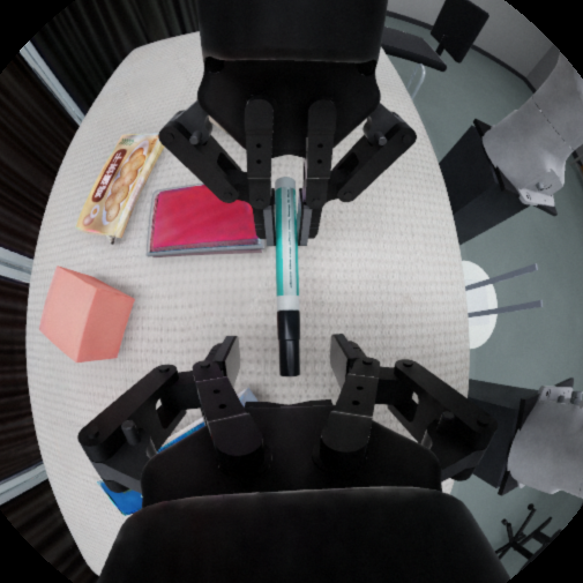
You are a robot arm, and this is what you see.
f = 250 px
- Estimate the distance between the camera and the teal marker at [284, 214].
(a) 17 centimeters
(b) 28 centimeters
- (a) 17 centimeters
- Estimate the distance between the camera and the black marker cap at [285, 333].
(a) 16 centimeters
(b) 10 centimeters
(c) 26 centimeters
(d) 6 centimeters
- (a) 16 centimeters
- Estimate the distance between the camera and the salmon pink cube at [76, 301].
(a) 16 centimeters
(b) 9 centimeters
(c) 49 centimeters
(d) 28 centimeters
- (a) 16 centimeters
